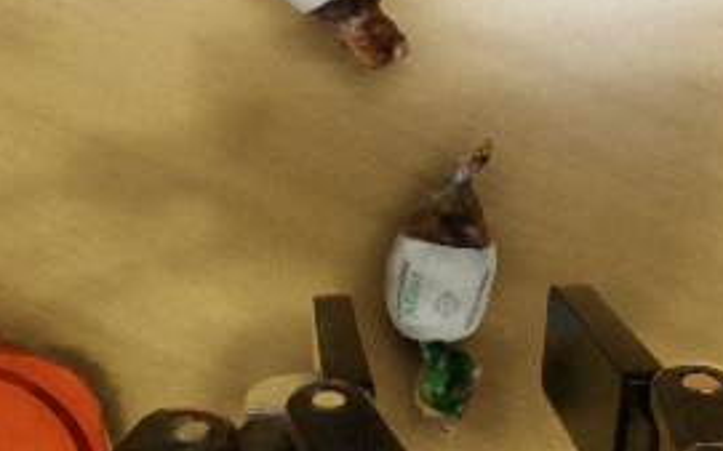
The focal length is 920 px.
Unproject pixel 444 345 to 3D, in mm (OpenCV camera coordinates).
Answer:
(17, 26, 198)

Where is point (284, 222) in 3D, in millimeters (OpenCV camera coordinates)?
(-17, 0, 196)

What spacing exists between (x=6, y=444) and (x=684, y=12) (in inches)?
6.53

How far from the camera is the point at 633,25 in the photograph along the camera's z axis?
19.2 centimetres

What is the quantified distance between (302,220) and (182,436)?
0.088m

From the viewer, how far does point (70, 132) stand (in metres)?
0.186

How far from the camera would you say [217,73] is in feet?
0.609

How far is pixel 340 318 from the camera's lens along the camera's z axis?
15.4 cm

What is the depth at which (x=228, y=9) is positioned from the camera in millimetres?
182

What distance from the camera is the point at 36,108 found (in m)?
0.183

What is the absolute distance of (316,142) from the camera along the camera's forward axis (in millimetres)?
192

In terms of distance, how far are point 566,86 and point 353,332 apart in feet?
0.249

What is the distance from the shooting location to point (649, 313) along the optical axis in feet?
0.693
